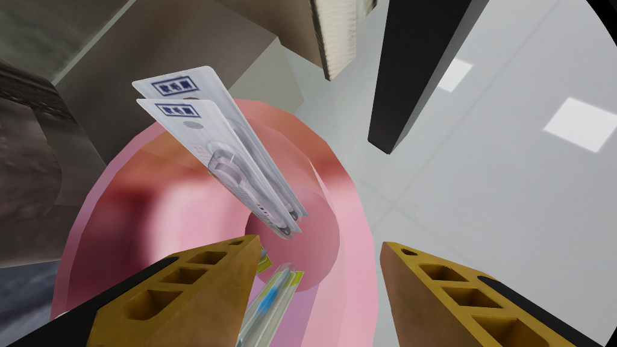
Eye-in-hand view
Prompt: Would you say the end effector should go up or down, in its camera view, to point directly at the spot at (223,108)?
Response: up

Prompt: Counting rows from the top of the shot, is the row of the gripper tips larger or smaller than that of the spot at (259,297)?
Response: smaller

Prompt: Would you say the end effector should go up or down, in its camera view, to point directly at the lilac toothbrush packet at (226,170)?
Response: up

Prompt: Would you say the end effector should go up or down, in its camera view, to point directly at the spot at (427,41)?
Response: up

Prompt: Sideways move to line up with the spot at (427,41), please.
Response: 6.3 cm to the right

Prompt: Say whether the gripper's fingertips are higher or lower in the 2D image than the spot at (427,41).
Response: lower

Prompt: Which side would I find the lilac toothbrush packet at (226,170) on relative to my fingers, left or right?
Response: left

